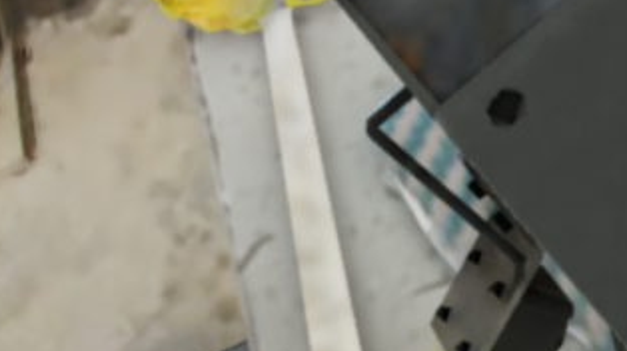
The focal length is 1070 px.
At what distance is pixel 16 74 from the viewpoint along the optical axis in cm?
156.1

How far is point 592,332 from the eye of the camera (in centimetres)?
39.5

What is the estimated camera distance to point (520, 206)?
0.149 meters

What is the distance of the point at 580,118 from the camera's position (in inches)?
5.71

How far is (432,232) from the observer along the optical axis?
43.4cm

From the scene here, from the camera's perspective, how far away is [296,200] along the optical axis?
45.6cm

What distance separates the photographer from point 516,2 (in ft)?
0.506

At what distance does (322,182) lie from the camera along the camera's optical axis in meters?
0.460

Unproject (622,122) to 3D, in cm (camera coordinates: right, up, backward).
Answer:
(4.3, 0.7, -14.6)

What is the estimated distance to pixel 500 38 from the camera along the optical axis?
149 mm

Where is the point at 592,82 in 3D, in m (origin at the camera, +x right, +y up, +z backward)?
(0.038, 0.013, -0.143)
